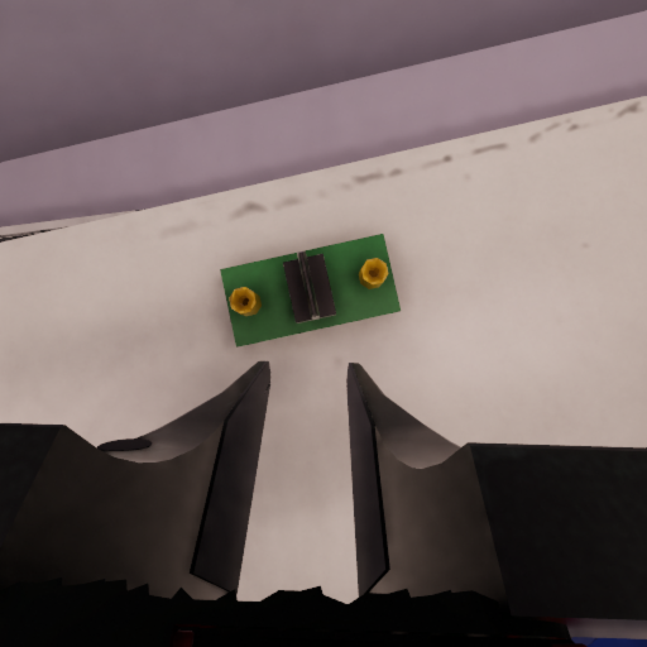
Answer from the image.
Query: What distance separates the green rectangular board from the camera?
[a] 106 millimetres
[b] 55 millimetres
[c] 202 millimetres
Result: c
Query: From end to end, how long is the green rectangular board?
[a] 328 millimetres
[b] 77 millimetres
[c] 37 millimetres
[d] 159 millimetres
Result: b
